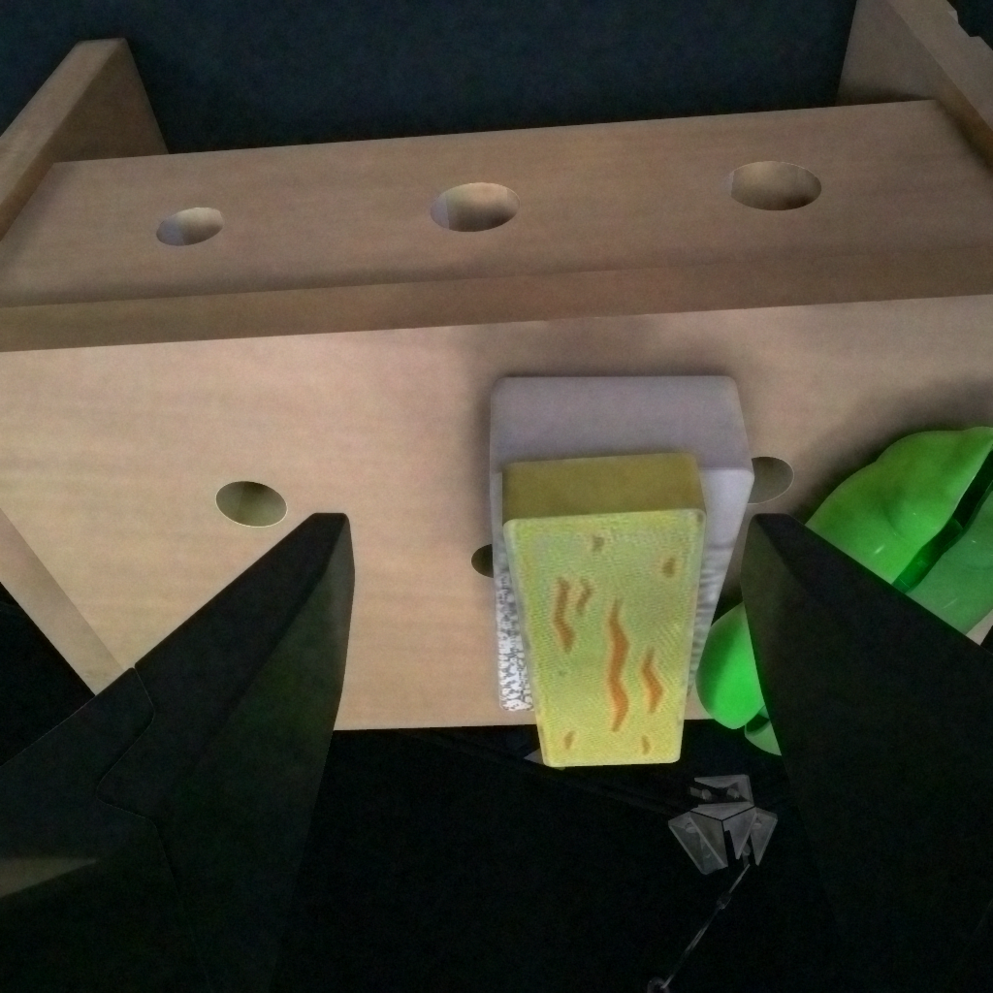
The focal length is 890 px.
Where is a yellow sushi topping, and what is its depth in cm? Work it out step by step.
Pixel: (603, 572)
Endpoints: (517, 617), (697, 605)
Apparent span = sqrt((697 - 517)**2 + (617 - 605)**2) = 180 px
Actual span ~ 2.6 cm
Distance from the camera = focal length * actual span / apparent span = 890 * 2.6 / 180 = 12.9 cm
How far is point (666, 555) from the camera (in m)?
0.12
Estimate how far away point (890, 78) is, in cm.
19.8
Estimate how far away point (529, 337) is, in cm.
13.4
